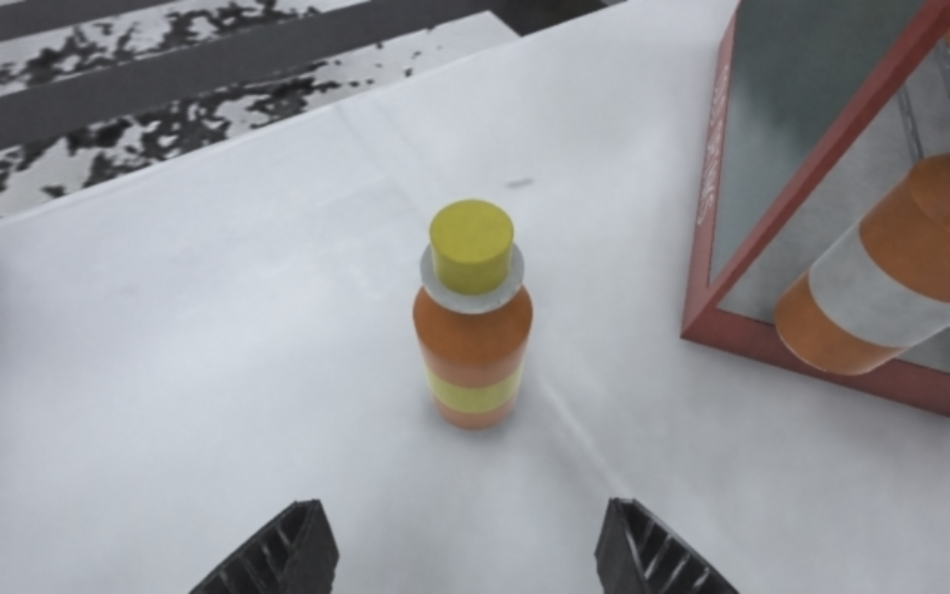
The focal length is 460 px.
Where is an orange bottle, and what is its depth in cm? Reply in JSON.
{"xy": [486, 315], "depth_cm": 13.7}
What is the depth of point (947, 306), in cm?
13.0
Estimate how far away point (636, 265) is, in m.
0.252
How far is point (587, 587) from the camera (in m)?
0.171
